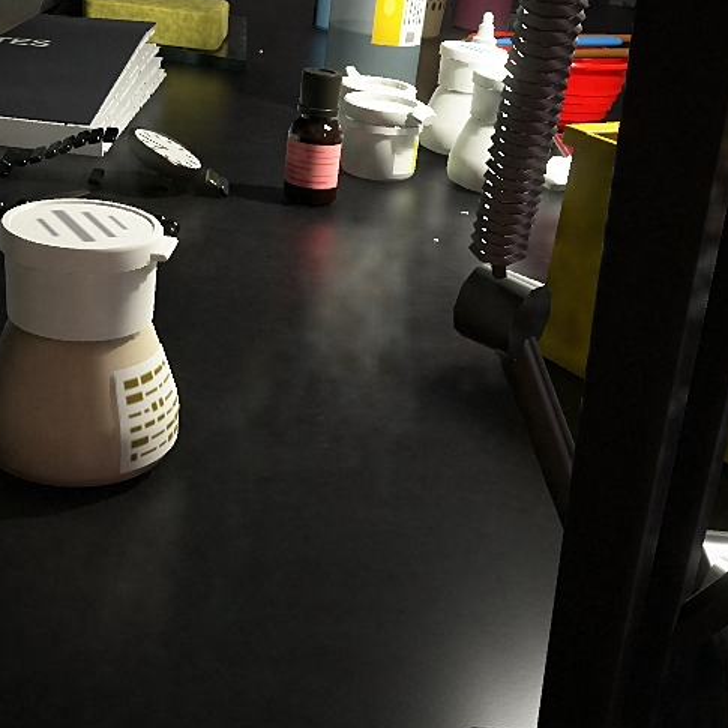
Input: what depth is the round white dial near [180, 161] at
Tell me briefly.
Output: Depth: 0.495m.
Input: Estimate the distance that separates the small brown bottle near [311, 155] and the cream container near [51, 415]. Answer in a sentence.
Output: The distance is about 0.263m.
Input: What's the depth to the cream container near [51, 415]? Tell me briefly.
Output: About 0.260m from the camera.
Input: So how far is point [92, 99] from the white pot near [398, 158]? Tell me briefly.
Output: 0.160m or so.
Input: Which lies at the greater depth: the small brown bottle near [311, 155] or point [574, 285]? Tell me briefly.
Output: The small brown bottle near [311, 155].
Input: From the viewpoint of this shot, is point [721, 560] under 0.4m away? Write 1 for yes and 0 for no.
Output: 1
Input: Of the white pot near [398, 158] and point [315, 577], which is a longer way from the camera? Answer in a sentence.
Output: The white pot near [398, 158] is deeper.
